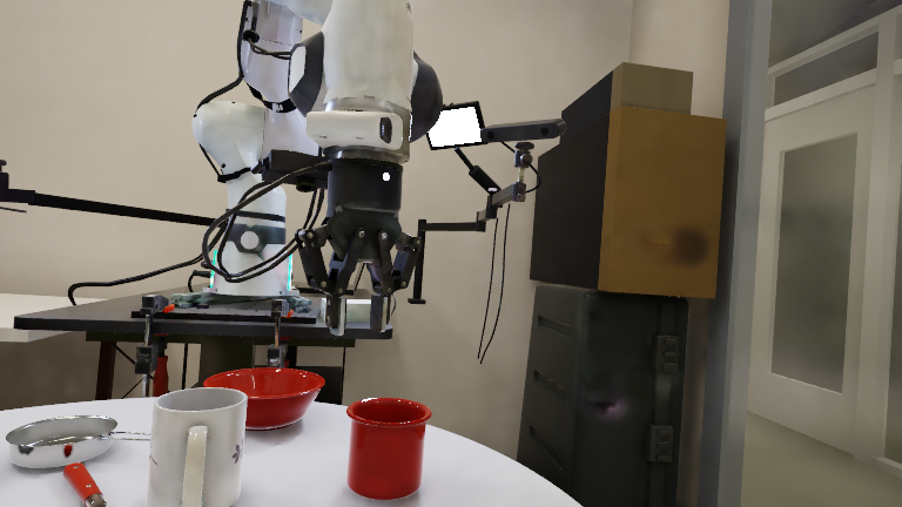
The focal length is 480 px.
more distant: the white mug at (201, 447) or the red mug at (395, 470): red mug
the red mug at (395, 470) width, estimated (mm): 78
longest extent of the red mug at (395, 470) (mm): 112
